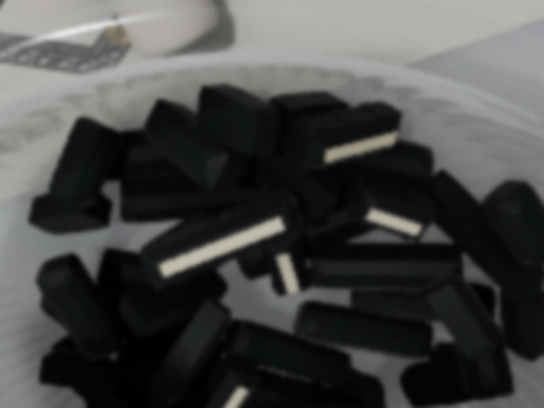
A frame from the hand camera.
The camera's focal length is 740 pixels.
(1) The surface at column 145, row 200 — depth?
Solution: I'd estimate 135 millimeters.
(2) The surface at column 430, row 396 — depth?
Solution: I'd estimate 159 millimeters.
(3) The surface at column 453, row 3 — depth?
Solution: I'd estimate 134 millimeters.
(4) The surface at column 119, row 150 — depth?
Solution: I'd estimate 132 millimeters.
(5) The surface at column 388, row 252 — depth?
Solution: I'd estimate 143 millimeters.
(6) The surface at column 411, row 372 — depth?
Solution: I'd estimate 160 millimeters.
